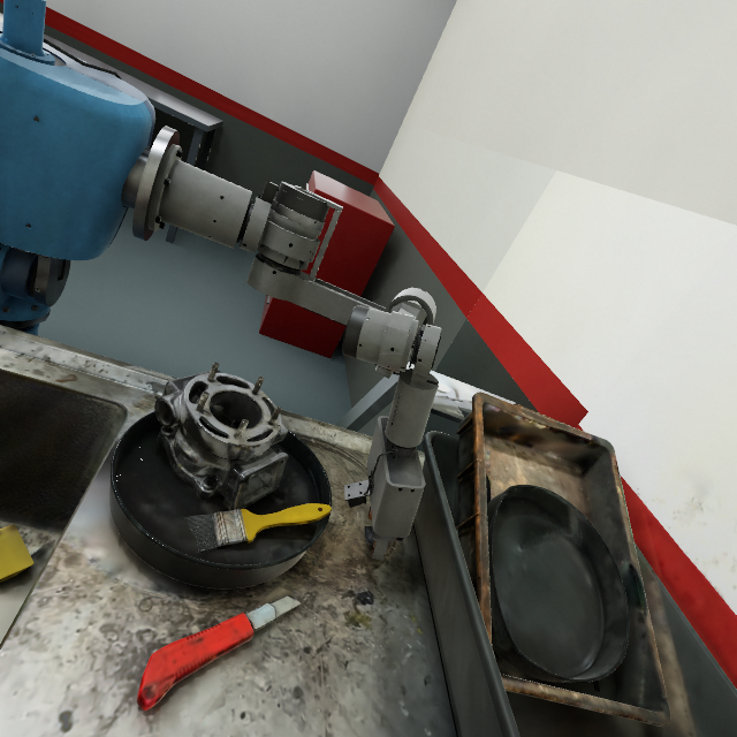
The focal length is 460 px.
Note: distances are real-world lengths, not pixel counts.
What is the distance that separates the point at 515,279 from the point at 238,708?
1.338 metres

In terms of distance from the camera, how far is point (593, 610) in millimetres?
642

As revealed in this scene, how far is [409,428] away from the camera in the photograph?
0.542 meters

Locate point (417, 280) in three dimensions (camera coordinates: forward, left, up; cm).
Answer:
(227.1, -24.1, 43.3)

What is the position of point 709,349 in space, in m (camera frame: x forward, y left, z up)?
(0.729, -0.539, 0.030)

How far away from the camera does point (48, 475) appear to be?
0.724m

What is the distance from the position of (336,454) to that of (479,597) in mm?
344

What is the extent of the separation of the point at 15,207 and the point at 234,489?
1.538 feet

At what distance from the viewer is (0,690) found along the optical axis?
14.23 inches

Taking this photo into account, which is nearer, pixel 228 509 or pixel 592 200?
pixel 228 509

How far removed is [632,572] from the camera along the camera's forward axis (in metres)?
0.643

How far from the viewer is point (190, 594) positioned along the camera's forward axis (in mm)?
488

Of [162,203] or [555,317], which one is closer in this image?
[162,203]

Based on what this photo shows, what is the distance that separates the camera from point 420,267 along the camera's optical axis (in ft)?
7.492

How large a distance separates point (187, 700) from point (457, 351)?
4.552ft

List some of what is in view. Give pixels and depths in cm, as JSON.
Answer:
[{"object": "grey metal engine cylinder", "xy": [229, 453], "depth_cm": 54.6}, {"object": "black round basin", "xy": [135, 479], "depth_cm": 54.8}, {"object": "yellow paint brush", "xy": [234, 534], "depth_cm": 53.4}, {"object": "red utility knife", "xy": [180, 666], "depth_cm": 41.7}, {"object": "black round pan", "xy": [532, 614], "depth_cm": 59.9}]

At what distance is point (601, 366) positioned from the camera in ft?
3.379
